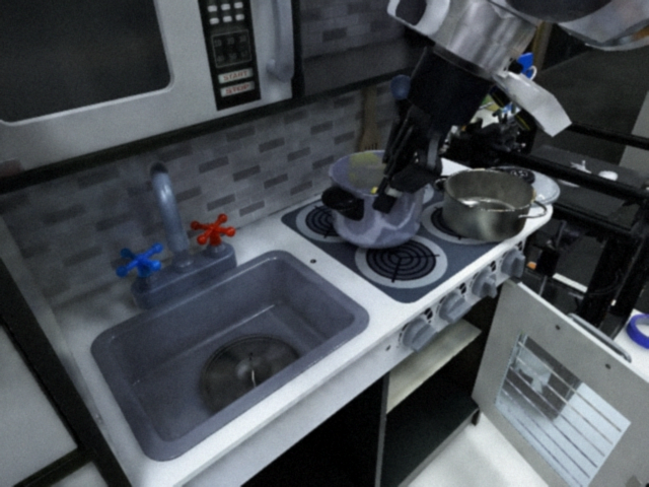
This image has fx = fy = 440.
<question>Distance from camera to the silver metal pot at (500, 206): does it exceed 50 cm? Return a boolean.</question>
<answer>true</answer>
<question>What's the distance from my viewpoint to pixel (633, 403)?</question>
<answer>Estimated at 56.1 cm.</answer>
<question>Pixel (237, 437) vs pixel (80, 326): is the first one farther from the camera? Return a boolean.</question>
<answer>false</answer>
